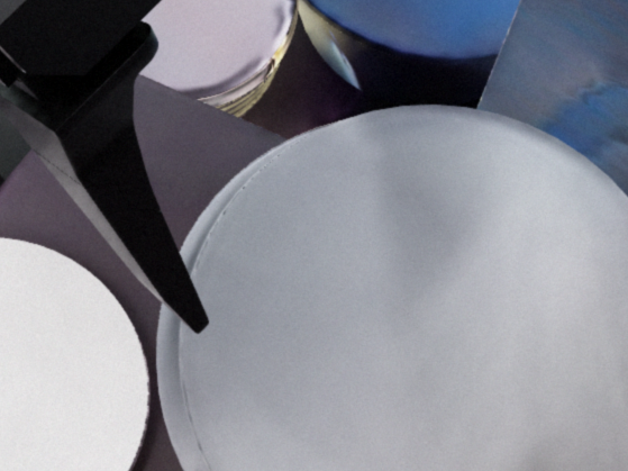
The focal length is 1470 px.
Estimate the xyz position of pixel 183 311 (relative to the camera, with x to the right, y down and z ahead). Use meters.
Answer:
(-0.030, 0.017, 0.336)

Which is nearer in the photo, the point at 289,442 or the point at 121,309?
the point at 289,442

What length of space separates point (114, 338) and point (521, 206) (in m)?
0.24

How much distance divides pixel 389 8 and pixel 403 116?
0.64 metres

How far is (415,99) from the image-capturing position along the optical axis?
1.25 metres

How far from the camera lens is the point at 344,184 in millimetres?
445

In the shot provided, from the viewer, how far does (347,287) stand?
438 millimetres

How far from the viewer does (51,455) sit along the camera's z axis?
2.035 feet

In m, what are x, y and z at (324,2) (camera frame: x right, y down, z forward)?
(0.007, -0.169, 1.072)

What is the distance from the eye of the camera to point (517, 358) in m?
0.43

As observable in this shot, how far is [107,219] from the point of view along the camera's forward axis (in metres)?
0.32

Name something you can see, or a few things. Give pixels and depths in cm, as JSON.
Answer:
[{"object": "light grey disc", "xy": [167, 391], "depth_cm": 44.1}]

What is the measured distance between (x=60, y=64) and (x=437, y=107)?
188 mm

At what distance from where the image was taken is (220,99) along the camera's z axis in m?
1.09

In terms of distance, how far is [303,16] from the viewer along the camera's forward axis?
4.023ft

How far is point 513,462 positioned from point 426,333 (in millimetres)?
46

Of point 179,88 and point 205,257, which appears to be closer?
point 205,257

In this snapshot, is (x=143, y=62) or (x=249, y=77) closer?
(x=143, y=62)
